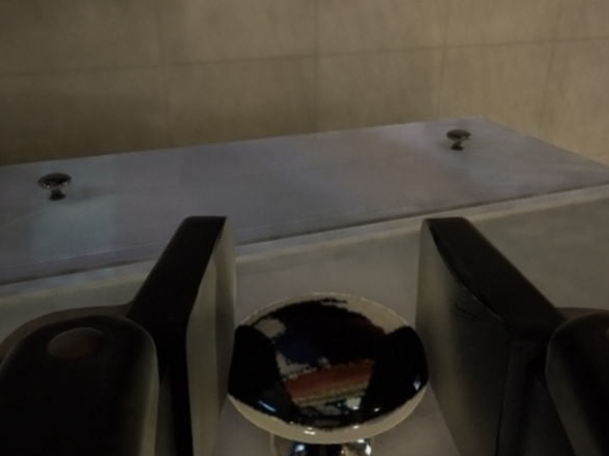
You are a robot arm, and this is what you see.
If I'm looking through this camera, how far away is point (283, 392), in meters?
Roughly 0.077 meters
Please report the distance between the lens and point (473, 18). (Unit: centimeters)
Roughly 97.1 centimeters
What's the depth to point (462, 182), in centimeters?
Roughly 64.5 centimeters
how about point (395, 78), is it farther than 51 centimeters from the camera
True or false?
True
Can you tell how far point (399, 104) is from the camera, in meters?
Roughly 0.983 meters
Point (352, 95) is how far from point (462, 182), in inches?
Roughly 13.9 inches
